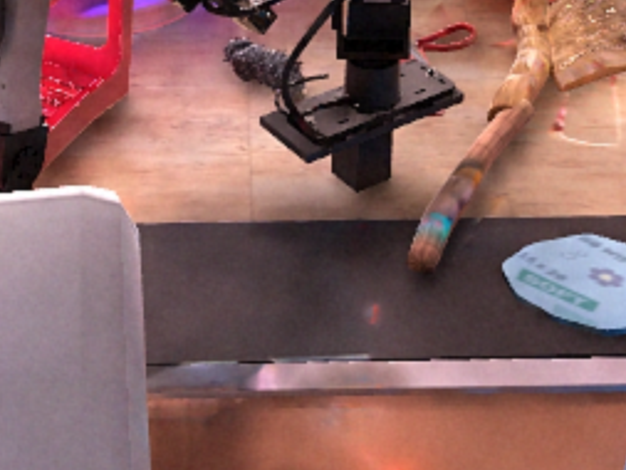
further back: the straw hand broom at (560, 33) or point (399, 33) = The straw hand broom at (560, 33)
nearer to lens (point (612, 65) / the light blue lid at (575, 285)) = The light blue lid at (575, 285)
point (399, 33) / the light blue lid at (575, 285) distance = 34 cm
depth reading for point (617, 16) = 222 cm
point (463, 134)/point (6, 110) farther from lens = Point (463, 134)
point (137, 45) camera distance = 223 cm
point (525, 11) camera distance = 222 cm
